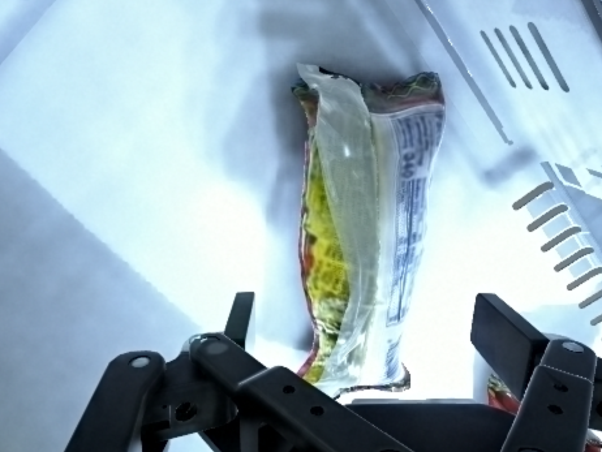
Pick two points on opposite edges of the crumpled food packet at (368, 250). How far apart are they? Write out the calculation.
Actual size: about 14.3 cm
Endpoints: (368, 83), (368, 389)
Size in pixels = 389 - 83 = 306 px
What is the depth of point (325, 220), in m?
0.182
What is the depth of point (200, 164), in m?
0.192
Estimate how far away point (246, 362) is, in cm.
10.5
